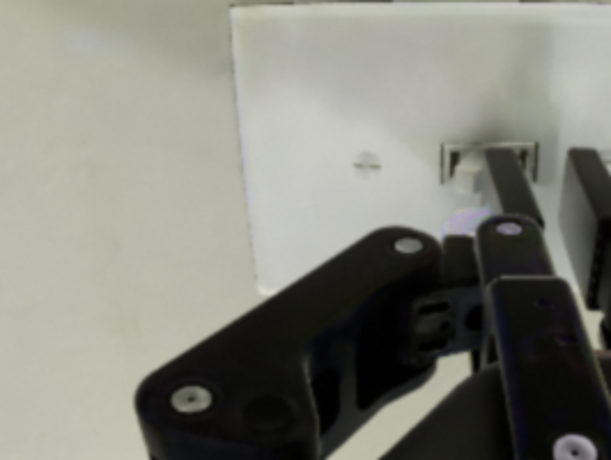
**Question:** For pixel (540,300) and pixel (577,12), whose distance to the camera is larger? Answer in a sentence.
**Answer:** I'd go with pixel (577,12).

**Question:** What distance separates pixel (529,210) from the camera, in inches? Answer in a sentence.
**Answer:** It's about 5.2 in away.

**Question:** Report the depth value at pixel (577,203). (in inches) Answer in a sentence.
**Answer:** It's roughly 5.7 in from the lens.

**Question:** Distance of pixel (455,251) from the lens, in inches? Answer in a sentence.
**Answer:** Pixel (455,251) sits about 4.9 in away.

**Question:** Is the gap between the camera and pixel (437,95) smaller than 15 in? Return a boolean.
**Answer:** True

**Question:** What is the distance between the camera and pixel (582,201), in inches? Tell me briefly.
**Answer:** Looks like 5.5 in.

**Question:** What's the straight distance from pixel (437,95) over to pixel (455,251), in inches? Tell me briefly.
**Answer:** Approximately 2.1 in.

